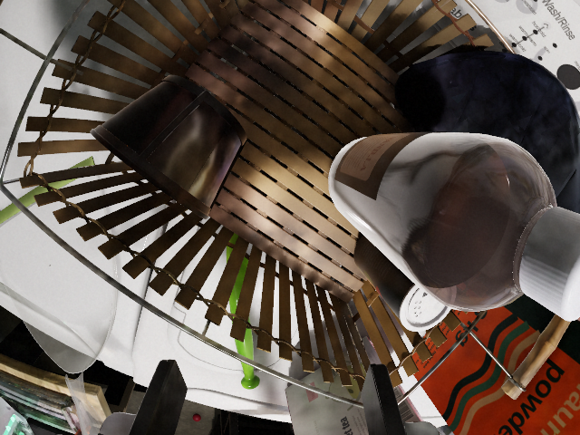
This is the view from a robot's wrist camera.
the dark brown cup near (196,156) depth (from camera) ... 5.4 inches.
viewer distance to the spot at (420,297) ... 6.1 inches.
depth to the spot at (561,36) ... 4.8 inches.
